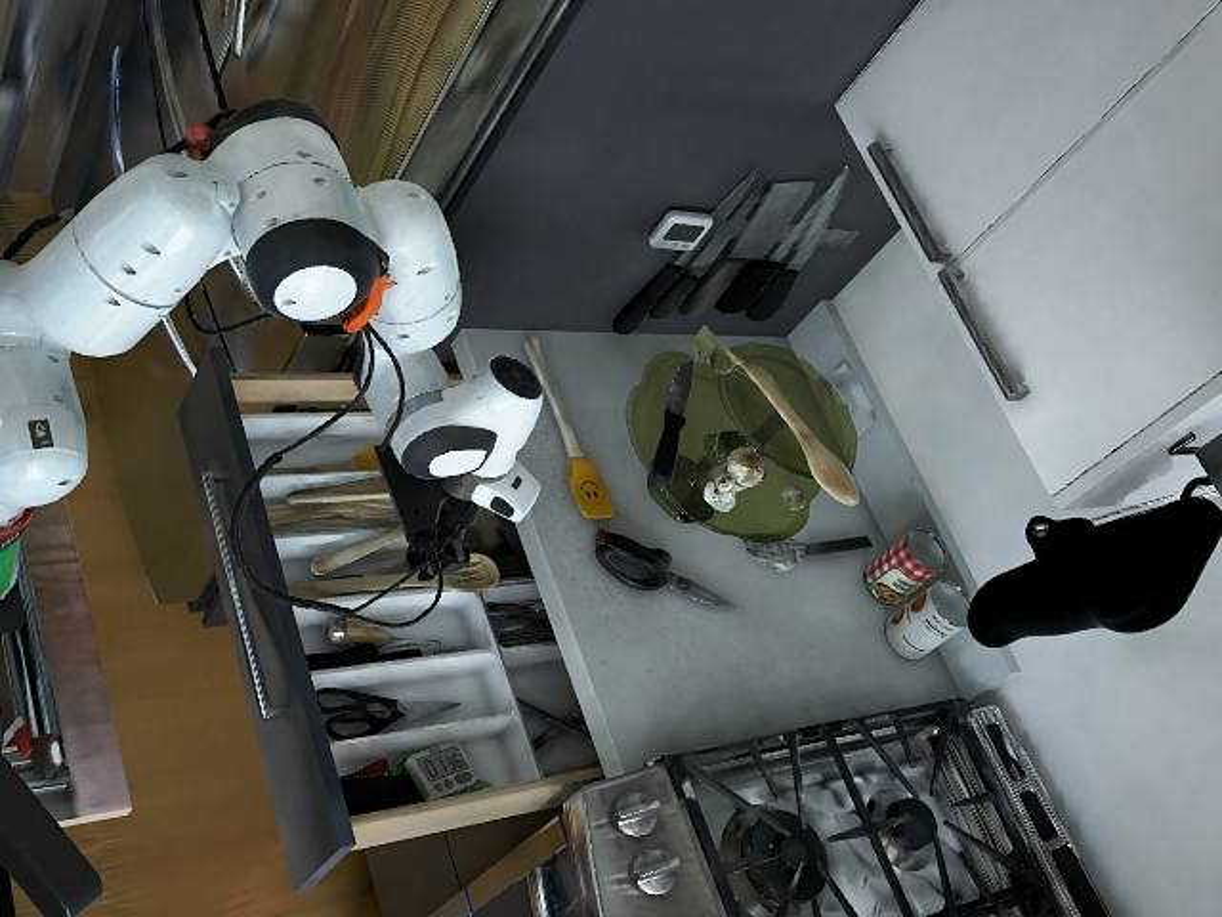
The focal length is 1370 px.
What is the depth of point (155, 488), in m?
2.35
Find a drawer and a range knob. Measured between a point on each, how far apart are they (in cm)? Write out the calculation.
Drawer: pixel (222, 465), depth: about 173.4 cm
Range knob: pixel (659, 868), depth: about 155.8 cm
Gap in the image plane: about 71.2 cm
Depth gap = 173.4 - 155.8 = 17.6 cm
Straight-line distance = sqrt(gap in the image plane^2 + depth gap^2) = sqrt(71.2^2 + 17.6^2) = 73.3 cm
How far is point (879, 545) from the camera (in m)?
2.13
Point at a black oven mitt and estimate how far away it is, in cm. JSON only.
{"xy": [1053, 593], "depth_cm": 150.7}
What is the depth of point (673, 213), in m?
1.85
